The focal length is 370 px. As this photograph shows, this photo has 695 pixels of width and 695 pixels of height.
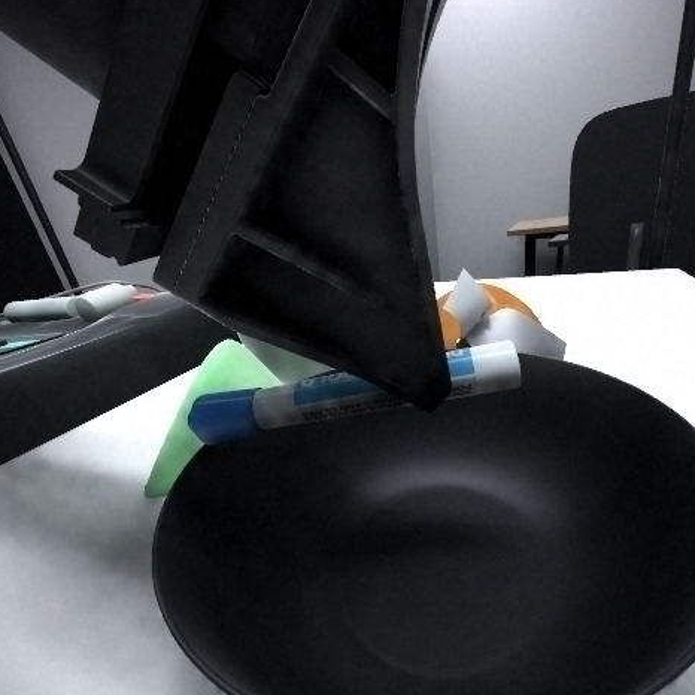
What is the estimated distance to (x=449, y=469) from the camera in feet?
0.635

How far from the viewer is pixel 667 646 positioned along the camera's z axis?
7.2 centimetres

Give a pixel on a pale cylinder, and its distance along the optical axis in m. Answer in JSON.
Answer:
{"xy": [55, 313], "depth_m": 0.639}

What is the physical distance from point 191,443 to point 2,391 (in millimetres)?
257

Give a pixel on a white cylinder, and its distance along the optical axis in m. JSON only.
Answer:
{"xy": [109, 294], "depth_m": 0.599}

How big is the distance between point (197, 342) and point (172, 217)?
1.636ft

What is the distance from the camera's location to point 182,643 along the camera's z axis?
7.5 cm

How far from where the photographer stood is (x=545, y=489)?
0.523 feet

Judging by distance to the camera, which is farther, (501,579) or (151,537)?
(151,537)

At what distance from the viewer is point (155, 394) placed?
41.9 cm

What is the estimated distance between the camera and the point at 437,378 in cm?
11.5

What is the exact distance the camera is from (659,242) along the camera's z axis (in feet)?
2.042

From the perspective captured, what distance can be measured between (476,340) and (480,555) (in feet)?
0.349

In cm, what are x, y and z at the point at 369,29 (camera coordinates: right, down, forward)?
(0.6, -6.6, 8.3)

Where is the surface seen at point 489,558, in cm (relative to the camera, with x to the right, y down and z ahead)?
(6.1, 9.0, 14.3)

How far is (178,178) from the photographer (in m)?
0.111

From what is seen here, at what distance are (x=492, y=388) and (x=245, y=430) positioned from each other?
0.293 feet

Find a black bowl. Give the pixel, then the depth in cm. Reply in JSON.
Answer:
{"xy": [570, 533], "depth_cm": 13.8}

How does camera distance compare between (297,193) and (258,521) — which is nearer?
(297,193)

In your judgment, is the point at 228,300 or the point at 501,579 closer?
the point at 228,300
